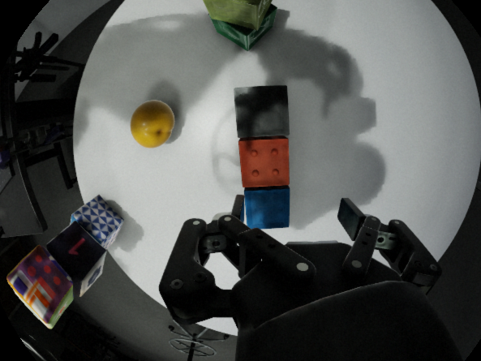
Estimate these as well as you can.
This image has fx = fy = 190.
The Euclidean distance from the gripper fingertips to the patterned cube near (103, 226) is 301 mm.
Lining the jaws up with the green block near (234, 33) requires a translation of 59 mm left and 176 mm up.
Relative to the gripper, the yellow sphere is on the left.
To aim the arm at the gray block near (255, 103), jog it 34 mm left and 86 mm up.
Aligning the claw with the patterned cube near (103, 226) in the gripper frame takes 288 mm left and 80 mm down.
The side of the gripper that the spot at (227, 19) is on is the left.
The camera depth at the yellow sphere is 184 mm.
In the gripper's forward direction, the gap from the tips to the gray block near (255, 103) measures 49 mm.
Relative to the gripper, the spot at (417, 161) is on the right.
